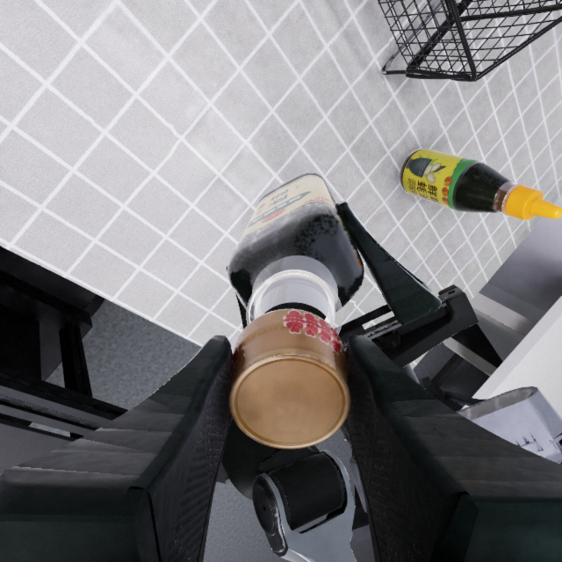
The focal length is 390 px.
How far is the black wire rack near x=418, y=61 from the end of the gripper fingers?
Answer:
14.6 in
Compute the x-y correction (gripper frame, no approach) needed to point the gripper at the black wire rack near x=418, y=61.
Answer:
5.0 in right, then 4.7 in up
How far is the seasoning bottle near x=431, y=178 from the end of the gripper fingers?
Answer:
15.2 in
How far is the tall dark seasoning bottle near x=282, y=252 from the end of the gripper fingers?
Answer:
2.4 in
